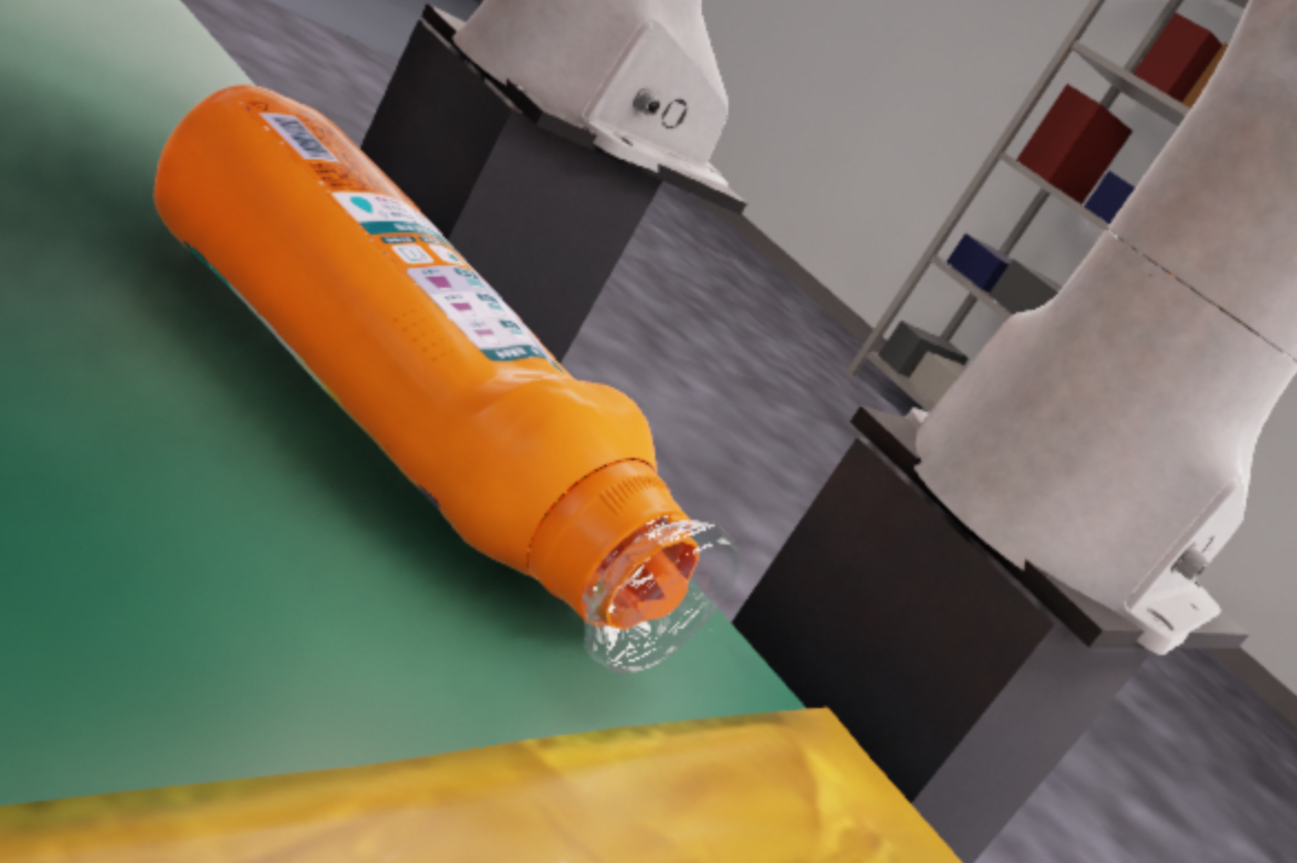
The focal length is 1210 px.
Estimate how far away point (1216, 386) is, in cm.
52.7
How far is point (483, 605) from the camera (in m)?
0.416
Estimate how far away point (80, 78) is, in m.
0.599
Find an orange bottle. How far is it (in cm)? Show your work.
Location: (233, 173)
Endpoints: (344, 411), (479, 275)
Size in the image = √((479 − 344)² + (411 − 275)²) = 192 px
Actual size ≈ 7.4 cm
Distance from the camera = focal length × actual size / size in the image = 1210 × 7.4 / 192 = 46.6 cm
